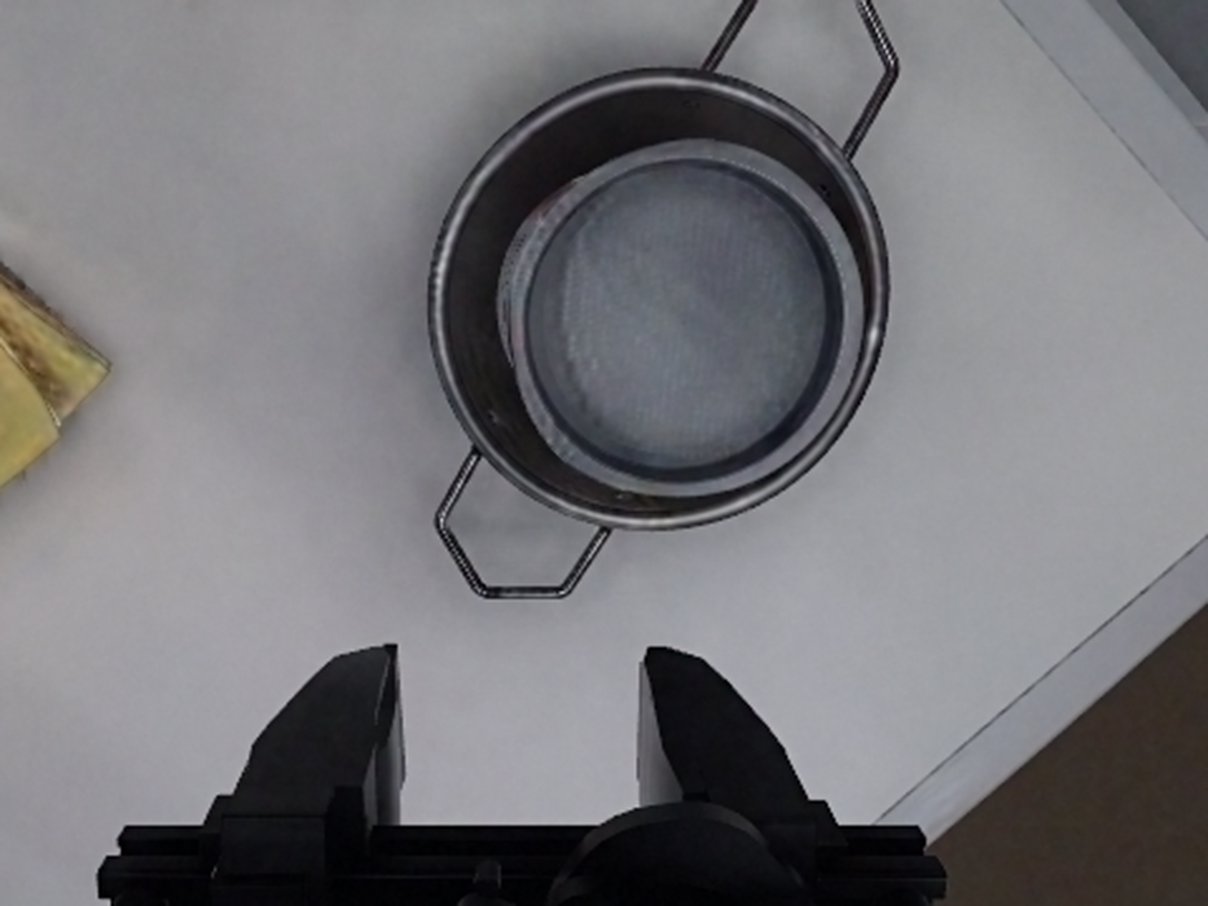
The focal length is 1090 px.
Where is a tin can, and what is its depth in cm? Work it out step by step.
Location: (612, 341)
Opposite edges: (516, 380), (855, 257)
Size in the image = sqrt((855 - 516)^2 + (380 - 257)^2) = 361 px
Physical size: about 6.7 cm
Depth = focal length * physical size / size in the image = 1090 * 6.7 / 361 = 20.2 cm
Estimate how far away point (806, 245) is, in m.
0.207
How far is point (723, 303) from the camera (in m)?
0.208
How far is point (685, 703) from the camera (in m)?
0.151
